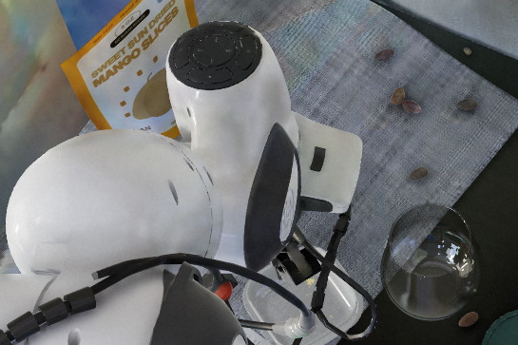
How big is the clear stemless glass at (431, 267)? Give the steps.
Real size ≈ 10.6 cm
Endpoints: (403, 211), (456, 316)
Apparent size = √((456 - 403)² + (316 - 211)²) = 118 px
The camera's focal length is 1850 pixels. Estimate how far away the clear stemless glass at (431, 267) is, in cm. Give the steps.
Distance from the camera = focal length · real size / apparent size = 1850 · 10.6 / 118 = 166.2 cm
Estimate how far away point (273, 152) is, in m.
1.34
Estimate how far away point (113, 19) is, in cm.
157.8
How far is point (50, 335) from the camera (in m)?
0.95
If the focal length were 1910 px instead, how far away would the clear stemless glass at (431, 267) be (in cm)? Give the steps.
Distance from the camera = focal length · real size / apparent size = 1910 · 10.6 / 118 = 171.6 cm
